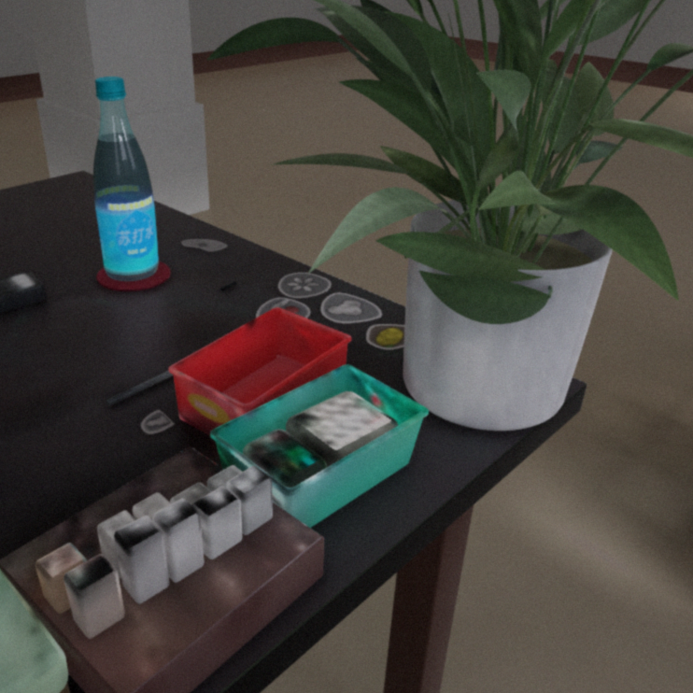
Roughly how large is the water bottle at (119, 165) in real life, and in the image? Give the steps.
Real span ≈ 20.8 cm
Endpoints: (112, 98), (133, 281)
Apparent span = √((133 − 112)² + (281 − 98)²) = 184 px
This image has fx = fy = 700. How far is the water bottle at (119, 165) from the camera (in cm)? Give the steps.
Distance from the camera = focal length × real span / apparent span = 700 × 20.8 / 184 = 79.1 cm
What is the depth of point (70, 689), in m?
0.40
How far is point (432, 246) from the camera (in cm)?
50.9
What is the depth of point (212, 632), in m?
0.39
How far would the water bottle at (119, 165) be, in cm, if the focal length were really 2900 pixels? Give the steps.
Distance from the camera = focal length × real span / apparent span = 2900 × 20.8 / 184 = 327.8 cm
